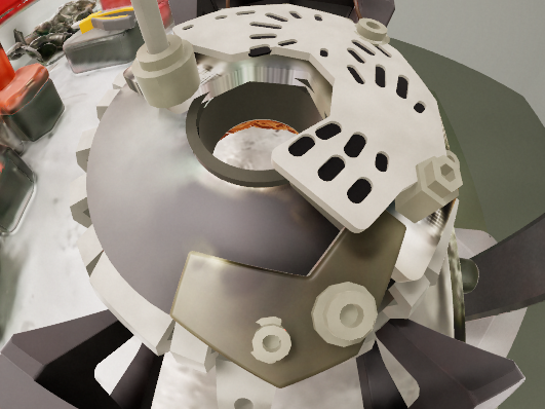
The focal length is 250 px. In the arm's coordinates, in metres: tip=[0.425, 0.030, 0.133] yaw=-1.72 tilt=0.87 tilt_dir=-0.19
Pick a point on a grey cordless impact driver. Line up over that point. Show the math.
Grey cordless impact driver: at (1, 198)
Going straight down, the gripper lands at: (261, 307)
Error right in the picture ≈ -0.226 m
Error up in the picture ≈ 0.033 m
Picture right, in the arm's axes = (cos(yaw), sin(yaw)) = (cos(-1.72), sin(-1.72)) = (-0.149, -0.989)
Picture up, in the arm's axes = (-sin(yaw), cos(yaw)) = (0.989, -0.149)
Move = error right × picture right + error up × picture up = -0.226 × (-0.149, -0.989) + 0.033 × (0.989, -0.149) = (0.066, 0.219) m
New position = tip + move = (0.425, 0.030) + (0.066, 0.219) = (0.491, 0.249) m
Distance to move = √(0.066² + 0.219²) = 0.229 m
Already lined up (within 0.02 m)? 0.229 ≥ 0.02, so no
